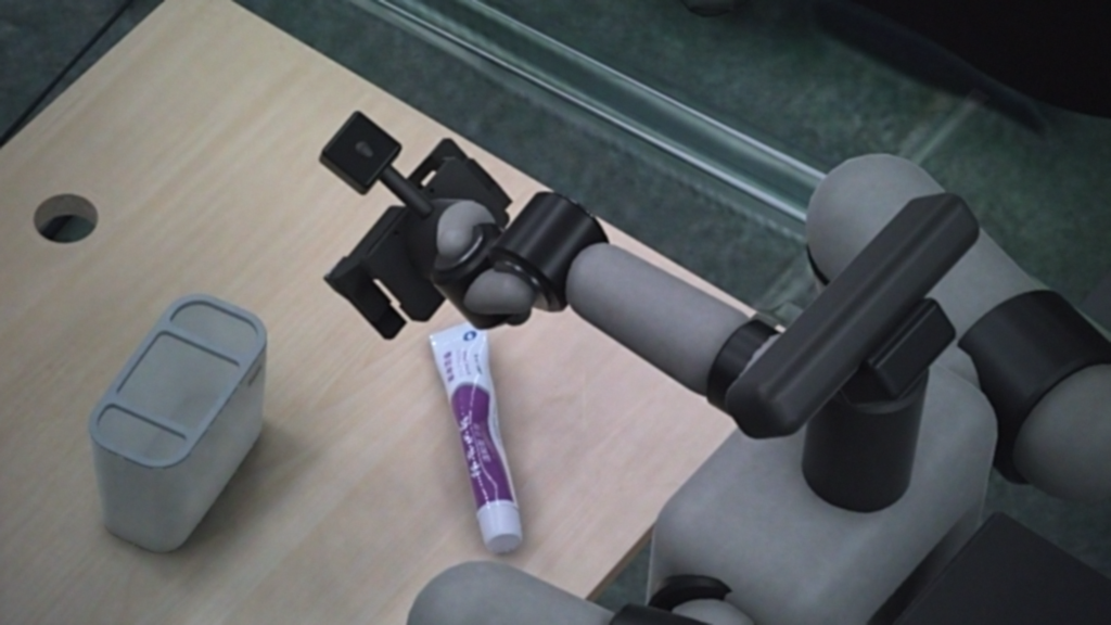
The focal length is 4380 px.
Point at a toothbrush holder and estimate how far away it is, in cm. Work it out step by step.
Position in the image: (170, 447)
Opposite edges: (105, 525), (253, 313)
Apparent size = √((253 - 105)² + (525 - 313)²) = 259 px
True size ≈ 18.4 cm
Depth = focal length · true size / apparent size = 4380 · 18.4 / 259 = 311.2 cm
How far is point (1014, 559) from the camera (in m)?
2.367
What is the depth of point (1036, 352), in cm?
241.3
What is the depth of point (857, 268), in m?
2.265
